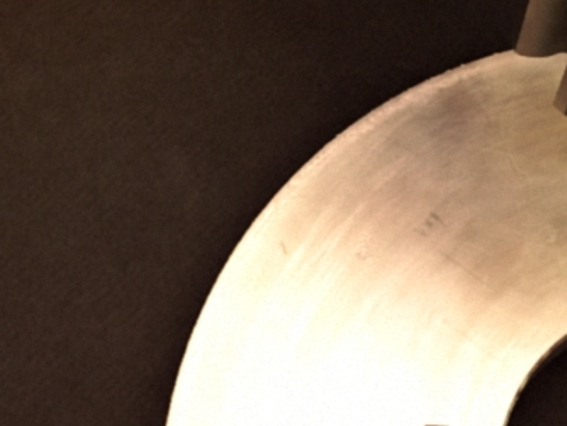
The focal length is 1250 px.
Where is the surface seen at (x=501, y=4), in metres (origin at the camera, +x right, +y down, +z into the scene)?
(0.035, -0.033, 0.198)

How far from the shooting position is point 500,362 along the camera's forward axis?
0.165 m

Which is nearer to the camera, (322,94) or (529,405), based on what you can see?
(529,405)

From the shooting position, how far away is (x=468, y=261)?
0.171 metres

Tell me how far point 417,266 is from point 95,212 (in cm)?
4.8

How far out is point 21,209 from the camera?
0.186 metres

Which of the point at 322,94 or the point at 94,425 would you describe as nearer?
the point at 94,425

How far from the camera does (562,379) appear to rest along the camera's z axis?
0.566 feet

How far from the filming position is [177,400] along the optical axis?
0.164 meters

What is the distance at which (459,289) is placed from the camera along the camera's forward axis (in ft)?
0.556

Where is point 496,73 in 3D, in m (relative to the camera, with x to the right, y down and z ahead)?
(0.031, -0.021, 0.183)

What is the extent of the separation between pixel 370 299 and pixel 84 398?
41 mm

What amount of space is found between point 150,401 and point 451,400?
4.1cm

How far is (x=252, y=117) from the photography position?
0.191 meters

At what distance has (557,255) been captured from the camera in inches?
6.73

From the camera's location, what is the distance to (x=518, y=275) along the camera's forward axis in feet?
0.558

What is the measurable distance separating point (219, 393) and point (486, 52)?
0.070 m

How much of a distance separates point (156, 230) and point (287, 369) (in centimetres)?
3.2

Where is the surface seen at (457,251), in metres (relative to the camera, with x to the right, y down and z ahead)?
(0.024, 0.005, 0.172)

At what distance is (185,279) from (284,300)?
18mm
